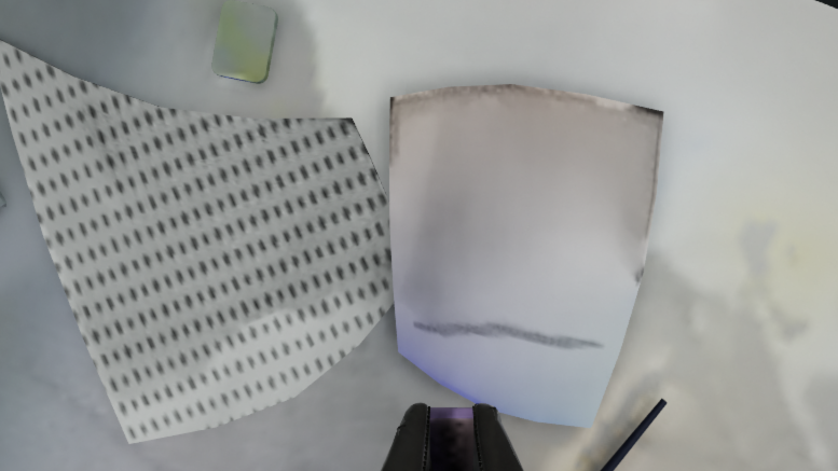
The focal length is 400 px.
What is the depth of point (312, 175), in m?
0.157
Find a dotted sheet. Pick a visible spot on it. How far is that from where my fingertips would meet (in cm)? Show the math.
Where the fingertips would meet: pixel (451, 423), depth ≈ 9.0 cm
Dotted sheet: pixel (160, 295), depth ≈ 16.0 cm
Forward = object depth − fingertip depth = 16.0 − 9.0 = 7.0 cm
Right of the fingertips ≈ -11.6 cm
Down from the fingertips ≈ -0.9 cm
Total distance = √(forward² + right² + down²) = √(7.0² + (-11.6)² + (-0.9)²) = 13.6 cm
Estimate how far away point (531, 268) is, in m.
0.150
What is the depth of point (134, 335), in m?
0.161
